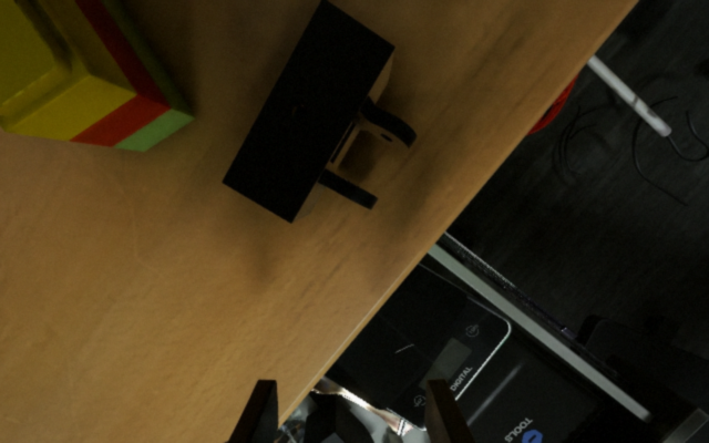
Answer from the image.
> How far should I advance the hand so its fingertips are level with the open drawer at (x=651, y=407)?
About 14.2cm.
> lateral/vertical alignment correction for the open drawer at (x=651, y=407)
Correction is 29.1cm to the right and 13.7cm down.
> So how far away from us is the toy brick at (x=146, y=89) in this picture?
Close to 10.9cm.
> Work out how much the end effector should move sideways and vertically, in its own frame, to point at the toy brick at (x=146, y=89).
The in-plane displacement from the gripper axis to the toy brick at (x=146, y=89) amounts to 7.9cm to the left and 11.9cm up.
